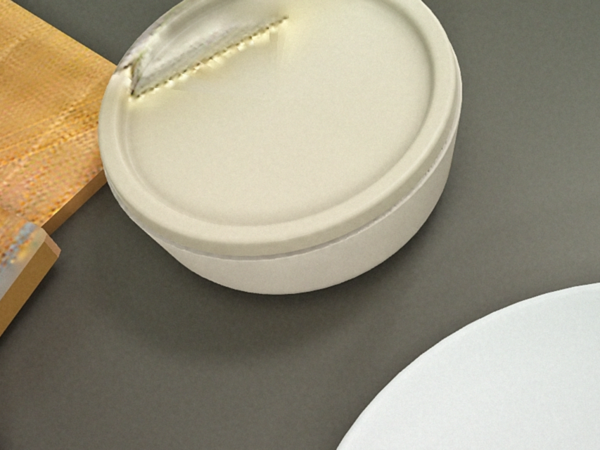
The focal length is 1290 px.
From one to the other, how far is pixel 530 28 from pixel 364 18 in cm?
7.5

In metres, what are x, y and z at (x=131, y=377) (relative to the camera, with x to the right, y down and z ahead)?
(-0.058, 0.053, 0.445)

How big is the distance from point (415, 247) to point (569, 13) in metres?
0.12

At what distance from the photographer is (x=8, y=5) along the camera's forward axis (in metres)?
0.56

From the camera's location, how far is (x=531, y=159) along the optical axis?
1.516 ft

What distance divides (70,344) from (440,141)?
15.0 centimetres

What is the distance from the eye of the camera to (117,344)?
17.87 inches

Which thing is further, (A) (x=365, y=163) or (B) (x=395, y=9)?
(B) (x=395, y=9)

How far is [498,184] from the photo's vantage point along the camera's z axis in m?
0.46

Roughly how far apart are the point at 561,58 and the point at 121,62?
0.539 feet

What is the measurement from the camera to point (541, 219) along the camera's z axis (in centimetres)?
44.6

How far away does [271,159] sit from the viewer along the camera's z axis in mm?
434

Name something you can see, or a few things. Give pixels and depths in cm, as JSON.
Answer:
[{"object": "cream round container", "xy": [259, 277], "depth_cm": 42.9}]

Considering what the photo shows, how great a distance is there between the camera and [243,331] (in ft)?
1.46

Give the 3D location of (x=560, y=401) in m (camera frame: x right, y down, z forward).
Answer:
(0.079, 0.054, 0.392)

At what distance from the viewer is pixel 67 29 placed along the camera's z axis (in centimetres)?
55.5

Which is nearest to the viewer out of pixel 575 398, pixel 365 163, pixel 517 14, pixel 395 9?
pixel 575 398

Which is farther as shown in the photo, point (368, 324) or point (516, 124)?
point (516, 124)
